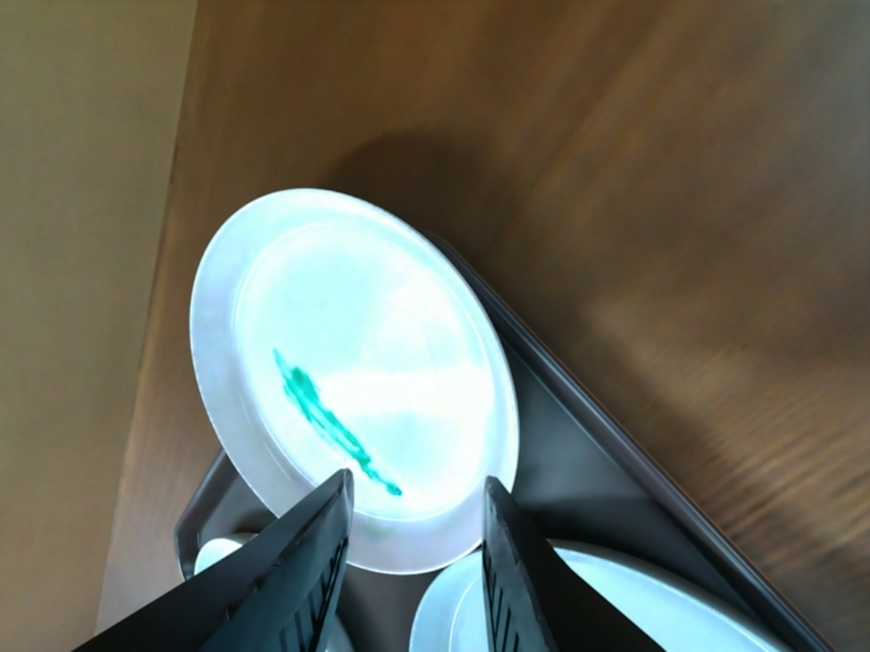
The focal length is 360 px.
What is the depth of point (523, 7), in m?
0.13
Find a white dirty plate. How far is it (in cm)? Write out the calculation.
Location: (361, 344)
Edges: (240, 208), (469, 552)
Span in the image = sqrt((469 - 240)^2 + (552 - 208)^2) = 413 px
Real span: about 18.3 cm
Depth = focal length * real span / span in the image = 360 * 18.3 / 413 = 16.0 cm
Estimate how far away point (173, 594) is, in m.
0.05
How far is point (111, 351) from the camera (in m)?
0.33
